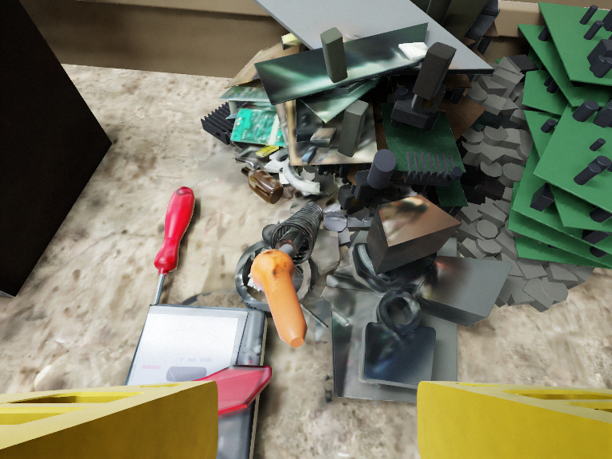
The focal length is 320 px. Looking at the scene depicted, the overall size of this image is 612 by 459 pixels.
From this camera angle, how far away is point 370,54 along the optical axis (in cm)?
28.0

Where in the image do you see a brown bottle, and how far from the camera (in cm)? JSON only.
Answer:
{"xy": [256, 180], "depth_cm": 39.4}

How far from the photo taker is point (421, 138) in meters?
0.323

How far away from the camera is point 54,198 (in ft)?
1.199

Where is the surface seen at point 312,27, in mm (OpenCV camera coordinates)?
(7, -199, 315)

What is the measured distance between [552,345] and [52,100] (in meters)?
0.591

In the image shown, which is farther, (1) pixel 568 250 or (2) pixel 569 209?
(1) pixel 568 250

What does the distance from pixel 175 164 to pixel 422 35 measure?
1.088 feet

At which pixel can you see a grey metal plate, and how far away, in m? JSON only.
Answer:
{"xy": [358, 308], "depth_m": 0.334}

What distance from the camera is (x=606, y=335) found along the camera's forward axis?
341 mm

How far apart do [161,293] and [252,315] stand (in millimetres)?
114

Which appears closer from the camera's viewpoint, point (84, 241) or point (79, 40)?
point (84, 241)

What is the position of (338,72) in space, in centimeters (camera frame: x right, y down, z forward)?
(2.7, -13.0, 26.5)

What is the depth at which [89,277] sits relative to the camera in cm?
35.0

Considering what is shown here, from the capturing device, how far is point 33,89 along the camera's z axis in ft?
1.056

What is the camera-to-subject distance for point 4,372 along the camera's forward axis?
300mm

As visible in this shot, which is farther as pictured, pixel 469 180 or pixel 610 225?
pixel 469 180

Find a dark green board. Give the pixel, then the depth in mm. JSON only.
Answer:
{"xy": [402, 49], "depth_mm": 274}

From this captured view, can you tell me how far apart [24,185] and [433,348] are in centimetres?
43.4

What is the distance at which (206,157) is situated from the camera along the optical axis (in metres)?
0.446

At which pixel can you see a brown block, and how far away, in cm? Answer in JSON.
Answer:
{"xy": [419, 233], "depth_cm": 27.2}

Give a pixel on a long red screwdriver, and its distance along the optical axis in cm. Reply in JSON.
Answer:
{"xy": [174, 228], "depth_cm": 35.7}
